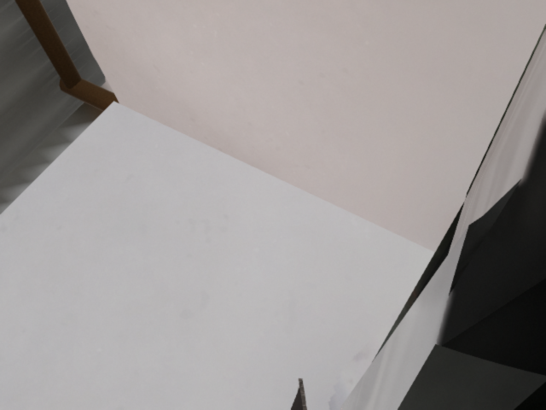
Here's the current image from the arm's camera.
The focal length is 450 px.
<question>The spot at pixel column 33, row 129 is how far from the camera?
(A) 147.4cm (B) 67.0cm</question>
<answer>A</answer>
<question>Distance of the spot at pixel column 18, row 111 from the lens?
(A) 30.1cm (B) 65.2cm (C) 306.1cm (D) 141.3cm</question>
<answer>D</answer>
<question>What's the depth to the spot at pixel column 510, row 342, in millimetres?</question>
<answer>19mm</answer>
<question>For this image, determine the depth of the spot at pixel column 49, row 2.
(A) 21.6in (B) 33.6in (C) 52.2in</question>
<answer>C</answer>
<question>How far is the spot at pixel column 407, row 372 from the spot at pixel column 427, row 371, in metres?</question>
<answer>0.004m</answer>
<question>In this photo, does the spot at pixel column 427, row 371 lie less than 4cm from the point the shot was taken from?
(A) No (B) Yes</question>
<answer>B</answer>
